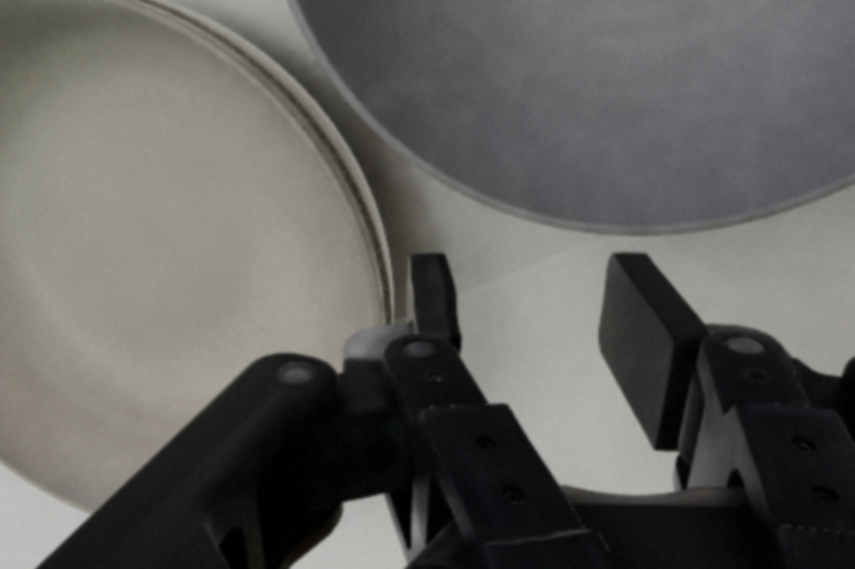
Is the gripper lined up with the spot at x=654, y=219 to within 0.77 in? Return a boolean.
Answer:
false
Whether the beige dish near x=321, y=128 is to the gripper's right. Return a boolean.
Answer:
false
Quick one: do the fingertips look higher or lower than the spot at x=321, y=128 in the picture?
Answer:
lower
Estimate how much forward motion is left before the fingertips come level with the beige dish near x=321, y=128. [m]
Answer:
0.103 m
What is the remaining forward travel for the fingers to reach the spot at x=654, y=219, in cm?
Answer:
3.3 cm
